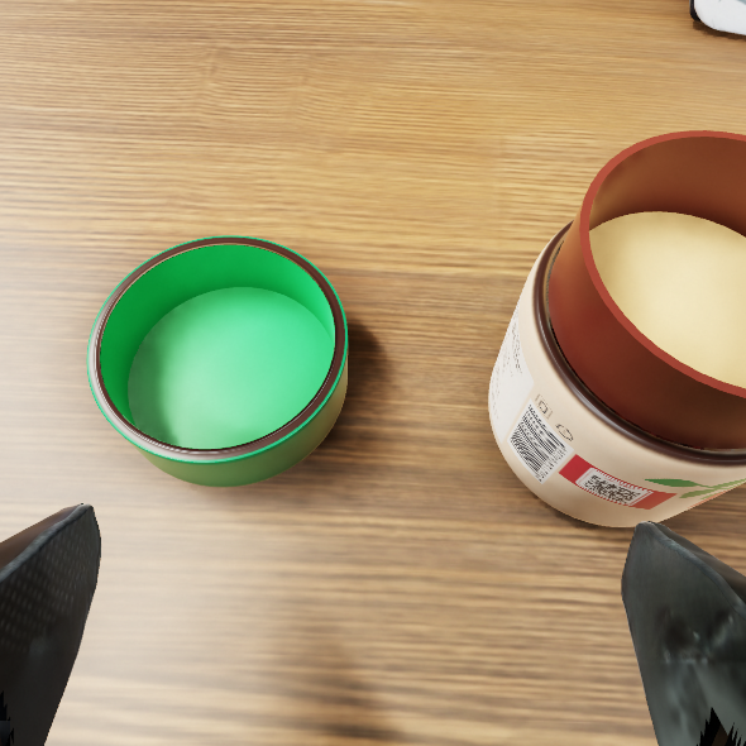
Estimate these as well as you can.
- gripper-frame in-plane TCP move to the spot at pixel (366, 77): left by 0.4 cm / up by 6.0 cm
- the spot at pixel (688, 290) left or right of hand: right
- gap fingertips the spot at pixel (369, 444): 7.5 cm
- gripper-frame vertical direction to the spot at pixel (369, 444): down
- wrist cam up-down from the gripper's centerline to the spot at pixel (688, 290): up by 2.7 cm
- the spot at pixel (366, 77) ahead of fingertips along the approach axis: 19.1 cm
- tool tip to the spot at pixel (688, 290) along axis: 4.7 cm
